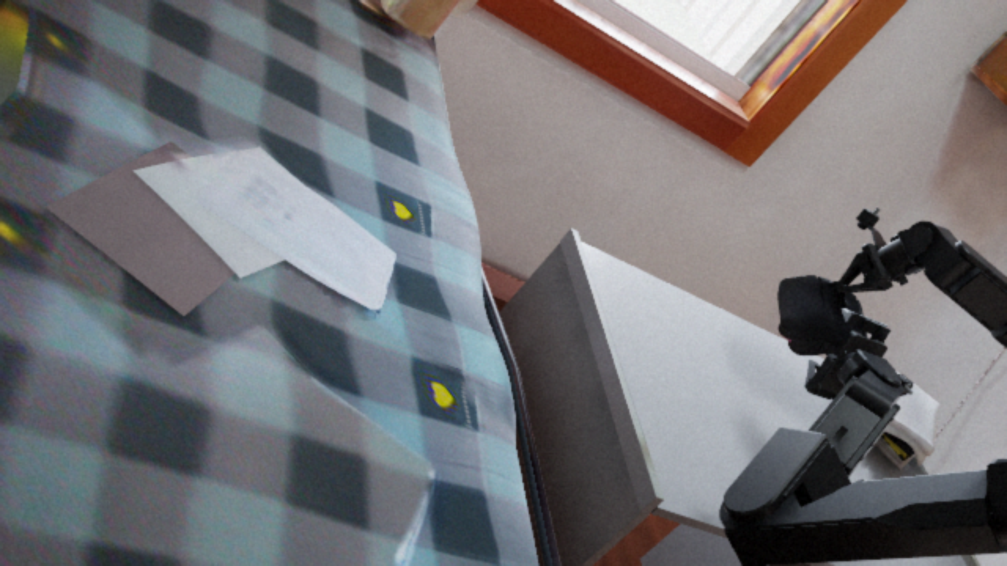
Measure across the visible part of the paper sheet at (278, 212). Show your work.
Physical span ≈ 29.7 cm
Opposite edges: (217, 172), (388, 283)
Span in the image = √((388 - 217)² + (283 - 172)²) = 204 px
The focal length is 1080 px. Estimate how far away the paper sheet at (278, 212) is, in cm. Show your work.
Distance from the camera = focal length × physical span / span in the image = 1080 × 29.7 / 204 = 157.2 cm
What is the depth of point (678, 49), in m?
2.771
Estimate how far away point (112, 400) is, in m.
1.158
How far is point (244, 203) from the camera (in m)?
1.546
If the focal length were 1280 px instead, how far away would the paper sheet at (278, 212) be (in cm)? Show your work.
Distance from the camera = focal length × physical span / span in the image = 1280 × 29.7 / 204 = 186.4 cm
